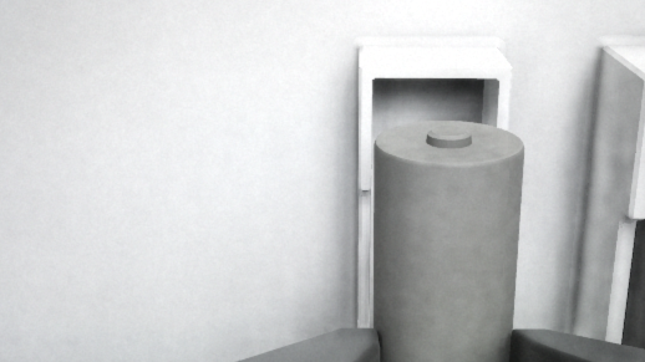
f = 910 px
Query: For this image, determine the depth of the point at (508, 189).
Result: 8.4 cm
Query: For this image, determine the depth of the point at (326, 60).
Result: 12.3 cm
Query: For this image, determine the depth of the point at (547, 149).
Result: 12.6 cm
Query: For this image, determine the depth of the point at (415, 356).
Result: 8.8 cm
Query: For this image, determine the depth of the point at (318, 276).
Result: 13.3 cm
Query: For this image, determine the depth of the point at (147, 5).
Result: 12.1 cm
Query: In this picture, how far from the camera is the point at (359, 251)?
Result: 12.1 cm
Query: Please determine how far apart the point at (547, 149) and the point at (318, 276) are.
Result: 3.7 cm
